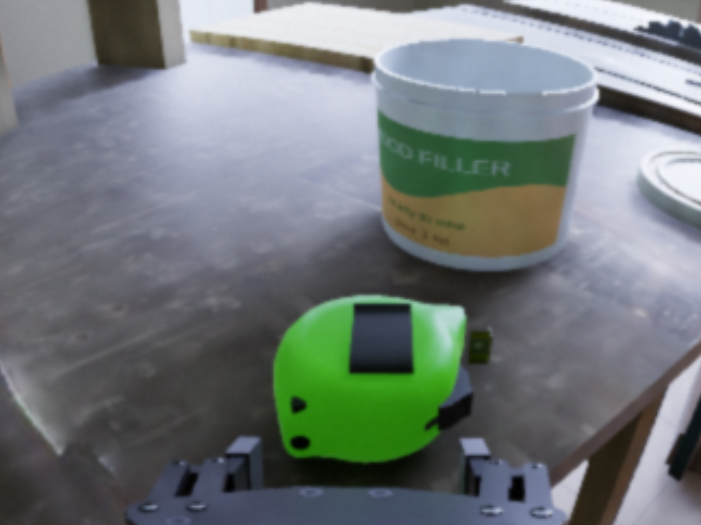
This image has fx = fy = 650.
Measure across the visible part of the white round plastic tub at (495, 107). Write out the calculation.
Physical span: about 9.7 cm
Edges: (379, 155), (583, 155)
Span in the image = 583 - 379 = 204 px
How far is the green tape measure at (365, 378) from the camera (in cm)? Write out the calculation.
Physical span: about 6.4 cm
Edges: (273, 378), (468, 378)
Span in the image = 468 - 273 = 195 px
Distance from the camera = focal length * physical span / span in the image = 650 * 6.4 / 195 = 21.3 cm
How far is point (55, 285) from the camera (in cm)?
30.1
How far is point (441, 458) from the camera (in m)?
0.217
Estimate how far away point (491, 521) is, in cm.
12.1
